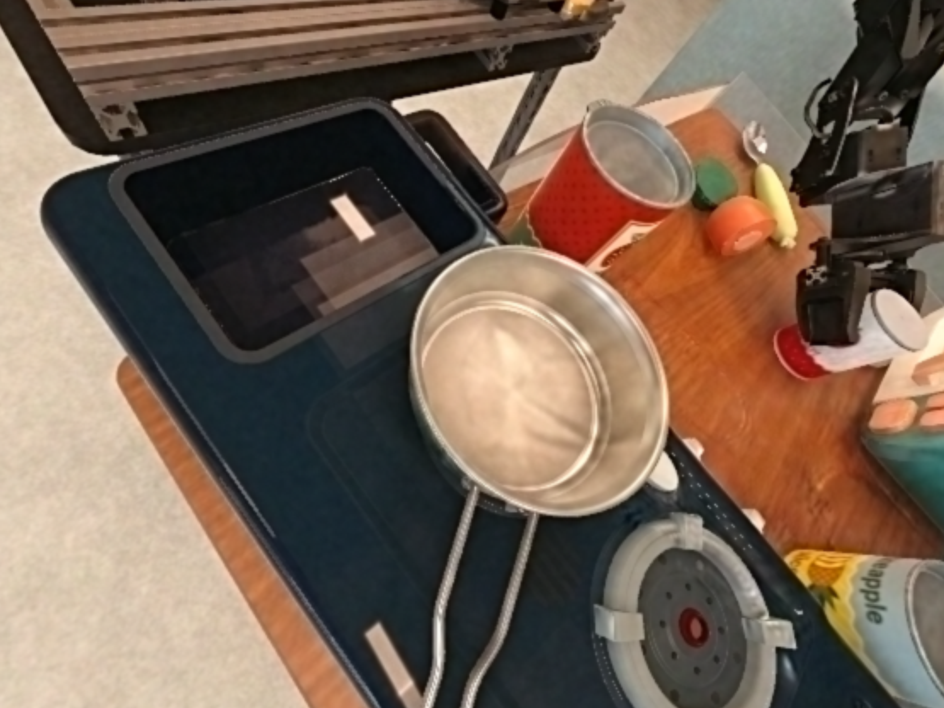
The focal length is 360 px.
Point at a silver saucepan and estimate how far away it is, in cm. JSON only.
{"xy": [487, 393], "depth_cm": 14.7}
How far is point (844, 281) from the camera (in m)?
0.23
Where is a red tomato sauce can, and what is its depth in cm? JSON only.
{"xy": [619, 154], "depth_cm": 18.4}
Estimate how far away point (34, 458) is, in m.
0.69
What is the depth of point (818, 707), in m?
0.15
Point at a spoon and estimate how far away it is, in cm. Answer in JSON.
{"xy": [756, 147], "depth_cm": 37.1}
